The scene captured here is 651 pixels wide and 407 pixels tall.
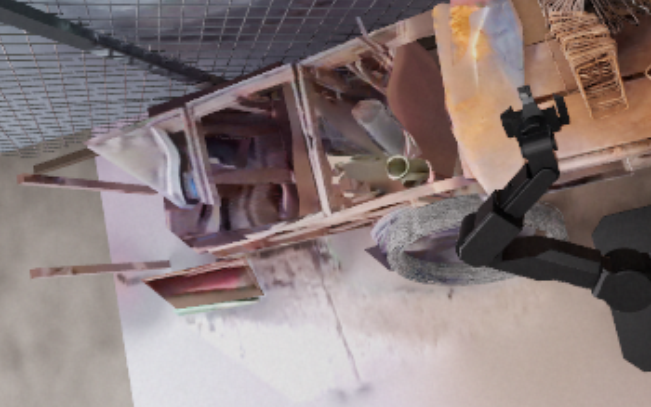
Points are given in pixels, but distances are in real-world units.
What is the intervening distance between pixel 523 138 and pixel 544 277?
366 millimetres

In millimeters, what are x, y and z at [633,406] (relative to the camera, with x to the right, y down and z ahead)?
(1282, 843, 2408)

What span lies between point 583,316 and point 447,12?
1476 mm

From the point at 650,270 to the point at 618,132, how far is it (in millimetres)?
429

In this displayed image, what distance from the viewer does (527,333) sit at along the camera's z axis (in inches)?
103.28

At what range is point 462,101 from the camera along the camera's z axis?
177.0 cm

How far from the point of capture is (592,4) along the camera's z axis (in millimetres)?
1514

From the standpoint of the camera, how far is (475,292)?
2741 mm

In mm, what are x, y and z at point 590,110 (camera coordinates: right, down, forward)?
(718, -251, 1576)

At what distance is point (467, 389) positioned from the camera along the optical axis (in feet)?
8.98

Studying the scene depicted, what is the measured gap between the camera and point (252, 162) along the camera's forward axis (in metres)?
2.52

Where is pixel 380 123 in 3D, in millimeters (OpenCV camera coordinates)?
(197, -271, 2081)

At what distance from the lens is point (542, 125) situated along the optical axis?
4.146 feet

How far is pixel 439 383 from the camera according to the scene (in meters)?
2.80

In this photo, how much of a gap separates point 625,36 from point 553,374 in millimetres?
1562

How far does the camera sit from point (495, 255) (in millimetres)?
1395

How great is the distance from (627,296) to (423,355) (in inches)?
62.70

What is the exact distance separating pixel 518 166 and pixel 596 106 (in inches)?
10.49
